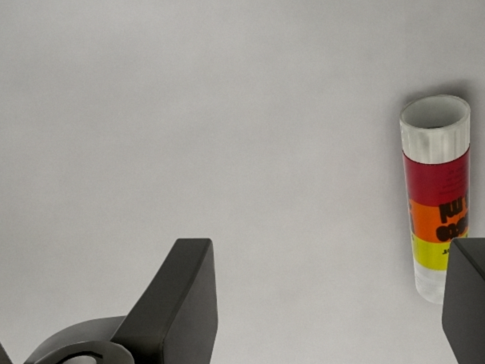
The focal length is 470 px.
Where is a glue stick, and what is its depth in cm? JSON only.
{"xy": [429, 202], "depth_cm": 21.4}
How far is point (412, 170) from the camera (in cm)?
20.8
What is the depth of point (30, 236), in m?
0.256
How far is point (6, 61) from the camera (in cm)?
19.3
